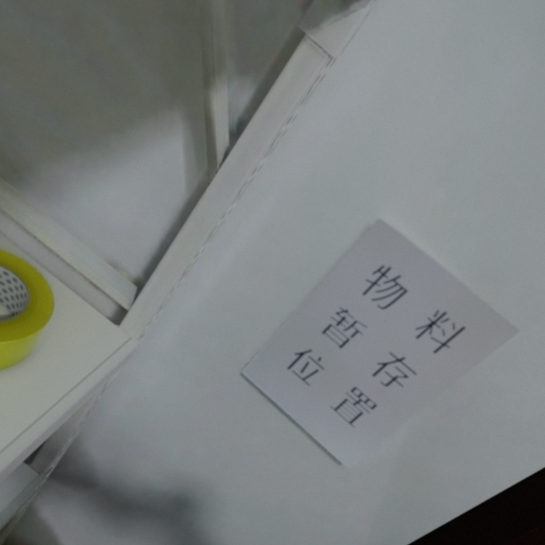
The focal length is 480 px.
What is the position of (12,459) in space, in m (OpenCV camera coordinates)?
(-0.226, 0.164, 0.413)

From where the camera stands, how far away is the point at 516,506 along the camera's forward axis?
629 millimetres

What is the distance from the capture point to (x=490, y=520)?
0.65m

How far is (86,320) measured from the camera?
572 mm

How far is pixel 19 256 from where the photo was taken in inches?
23.04

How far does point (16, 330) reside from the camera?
1.486 ft

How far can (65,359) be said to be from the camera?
0.52 m

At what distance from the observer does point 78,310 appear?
1.892 feet

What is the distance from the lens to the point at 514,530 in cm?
64.5

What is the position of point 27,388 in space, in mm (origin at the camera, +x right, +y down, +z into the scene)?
(-239, 114, 469)

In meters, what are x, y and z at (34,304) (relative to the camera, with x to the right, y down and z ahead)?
(-0.238, 0.033, 0.487)

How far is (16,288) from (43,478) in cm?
41.6

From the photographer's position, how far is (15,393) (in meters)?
0.46
